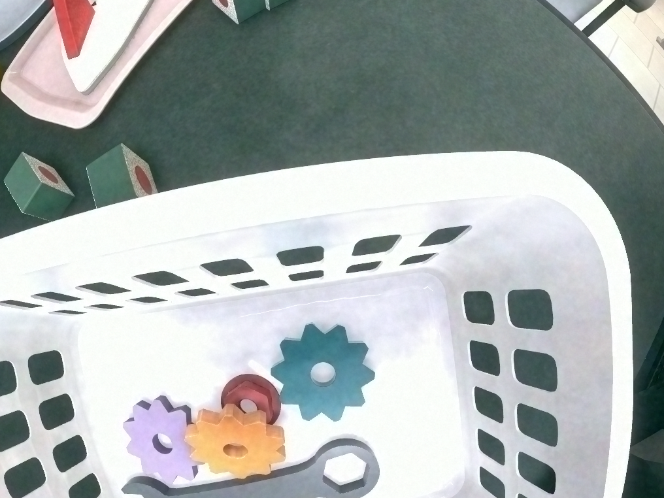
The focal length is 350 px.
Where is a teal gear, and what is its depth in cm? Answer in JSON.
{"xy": [349, 392], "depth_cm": 17.6}
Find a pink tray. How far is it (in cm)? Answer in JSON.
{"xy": [49, 99], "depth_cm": 16.2}
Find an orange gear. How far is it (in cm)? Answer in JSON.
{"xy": [258, 448], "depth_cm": 16.0}
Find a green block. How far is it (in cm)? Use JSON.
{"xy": [28, 189], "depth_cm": 13.4}
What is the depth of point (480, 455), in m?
0.173
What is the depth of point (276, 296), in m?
0.179
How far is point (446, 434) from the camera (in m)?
0.192
